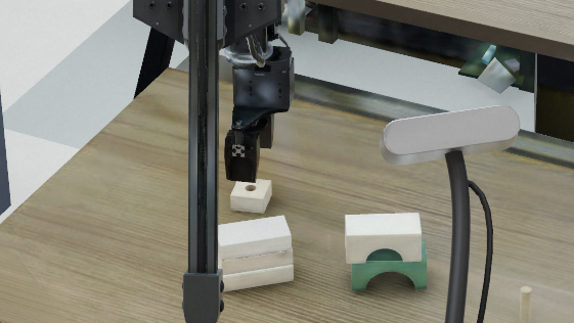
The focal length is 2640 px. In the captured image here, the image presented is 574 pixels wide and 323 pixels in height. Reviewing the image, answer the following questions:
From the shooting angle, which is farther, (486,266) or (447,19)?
(447,19)

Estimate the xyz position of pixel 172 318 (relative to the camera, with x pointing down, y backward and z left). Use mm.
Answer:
(127, -2128, 92)

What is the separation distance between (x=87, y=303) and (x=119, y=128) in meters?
0.27

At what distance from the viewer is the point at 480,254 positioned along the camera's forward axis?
2.19 m

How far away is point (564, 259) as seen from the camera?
218.6 cm

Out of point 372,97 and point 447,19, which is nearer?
point 447,19

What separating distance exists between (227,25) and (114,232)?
16.65 inches

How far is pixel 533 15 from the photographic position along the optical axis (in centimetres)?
225.5

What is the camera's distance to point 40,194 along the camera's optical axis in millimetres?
2283

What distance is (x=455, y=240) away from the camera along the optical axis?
166.8 centimetres

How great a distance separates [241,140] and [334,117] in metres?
0.23

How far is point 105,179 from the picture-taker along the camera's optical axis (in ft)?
7.55

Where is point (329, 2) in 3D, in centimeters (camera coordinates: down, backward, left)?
(-13.9, -230.7, -3.8)

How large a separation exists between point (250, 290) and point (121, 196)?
181 millimetres

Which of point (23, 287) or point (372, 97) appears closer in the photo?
point (23, 287)

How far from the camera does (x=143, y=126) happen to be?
2373 mm

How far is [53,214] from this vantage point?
225.8 centimetres

